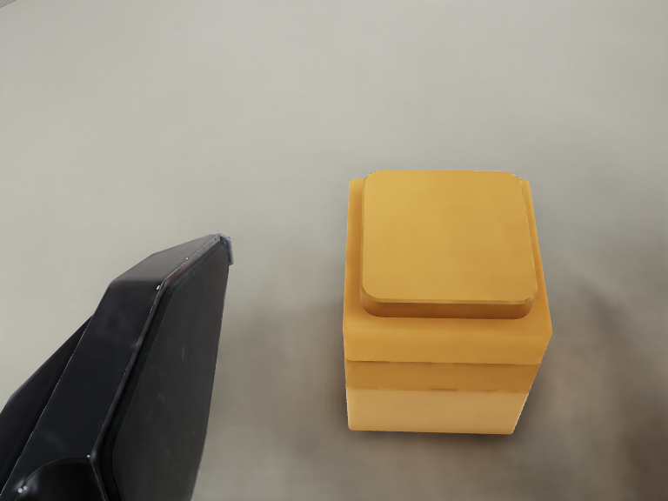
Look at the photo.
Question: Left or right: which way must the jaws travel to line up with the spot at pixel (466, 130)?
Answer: Right.

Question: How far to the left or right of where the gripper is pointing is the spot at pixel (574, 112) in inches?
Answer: Right 1.6 inches.

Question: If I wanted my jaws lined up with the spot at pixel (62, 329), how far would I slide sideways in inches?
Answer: Left 3.2 inches.

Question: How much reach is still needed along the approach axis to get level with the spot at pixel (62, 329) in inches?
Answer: 1.0 inches.

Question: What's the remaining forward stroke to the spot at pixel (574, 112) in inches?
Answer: 3.6 inches.

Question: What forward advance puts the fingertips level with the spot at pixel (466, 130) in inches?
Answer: 3.4 inches.

